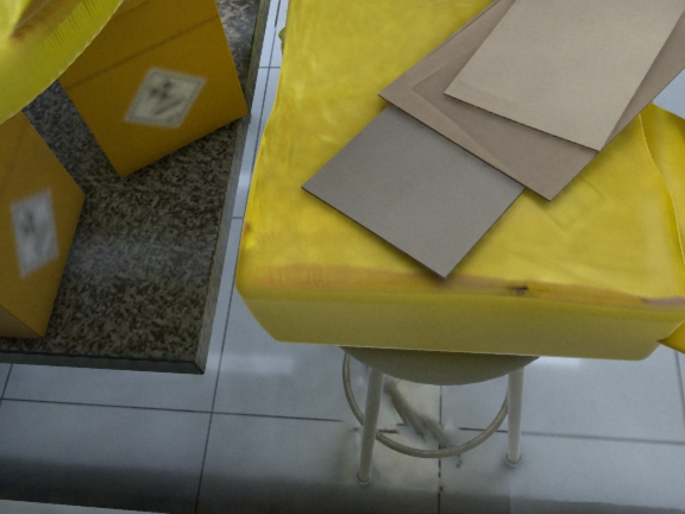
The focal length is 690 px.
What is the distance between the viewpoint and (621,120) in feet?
2.072

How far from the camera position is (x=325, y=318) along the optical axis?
0.629m

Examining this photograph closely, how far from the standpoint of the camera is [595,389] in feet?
4.390

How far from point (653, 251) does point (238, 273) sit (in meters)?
0.355

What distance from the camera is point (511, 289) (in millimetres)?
574

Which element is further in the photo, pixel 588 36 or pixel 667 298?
pixel 588 36

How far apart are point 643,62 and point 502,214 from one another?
0.225 m

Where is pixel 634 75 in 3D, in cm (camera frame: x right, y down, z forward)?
(27.6, -17.2, 65.7)

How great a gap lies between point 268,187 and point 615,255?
311 millimetres

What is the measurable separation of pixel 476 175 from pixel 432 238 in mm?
79

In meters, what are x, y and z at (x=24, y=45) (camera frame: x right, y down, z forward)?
(-0.179, -0.119, 0.385)

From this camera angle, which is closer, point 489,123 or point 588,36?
point 489,123

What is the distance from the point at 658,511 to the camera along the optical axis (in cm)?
123.2

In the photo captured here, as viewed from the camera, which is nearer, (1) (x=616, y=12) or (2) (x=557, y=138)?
(2) (x=557, y=138)

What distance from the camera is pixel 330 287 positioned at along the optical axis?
1.917 feet

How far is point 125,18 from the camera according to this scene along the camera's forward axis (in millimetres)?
610

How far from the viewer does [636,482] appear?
125.6 cm
